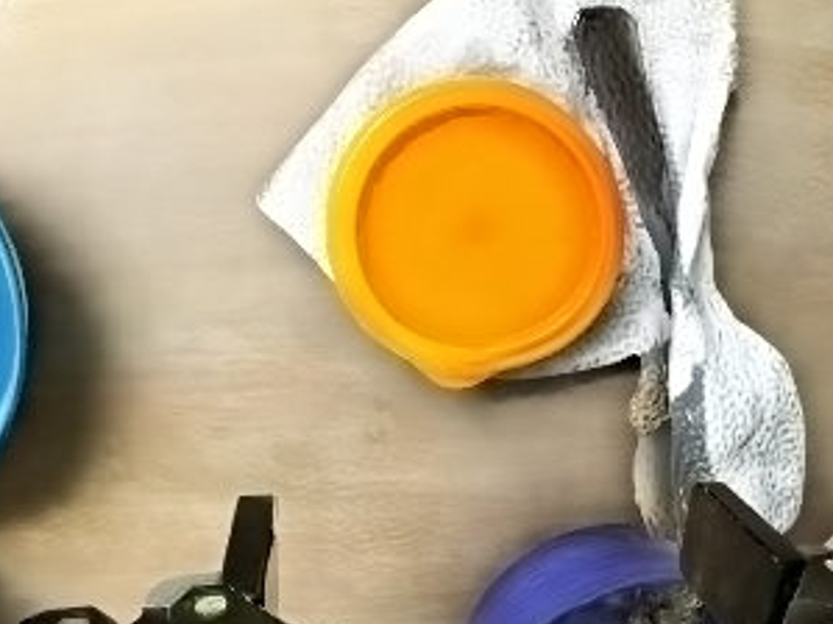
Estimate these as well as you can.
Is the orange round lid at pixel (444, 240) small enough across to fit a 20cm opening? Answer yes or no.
yes
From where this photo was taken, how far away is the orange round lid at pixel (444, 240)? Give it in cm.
about 20.8cm
